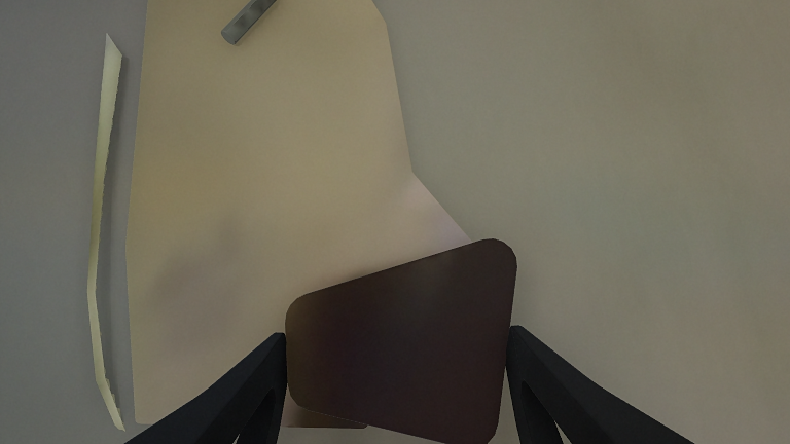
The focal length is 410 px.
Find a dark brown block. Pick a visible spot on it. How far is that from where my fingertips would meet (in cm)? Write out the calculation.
Where the fingertips would meet: at (396, 345), depth ≈ 11.8 cm
Dark brown block: at (394, 326), depth ≈ 11.9 cm
Forward = object depth - fingertip depth = 11.9 - 11.8 = 0.1 cm
Right of the fingertips ≈ -0.1 cm
Down from the fingertips ≈ -0.5 cm
Straight-line distance = √(forward² + right² + down²) = √(0.1² + (-0.1)² + (-0.5)²) = 0.5 cm
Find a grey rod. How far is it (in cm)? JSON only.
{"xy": [238, 31], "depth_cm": 19.3}
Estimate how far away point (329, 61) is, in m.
0.194
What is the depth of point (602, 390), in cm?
7.9
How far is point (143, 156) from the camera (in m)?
0.176
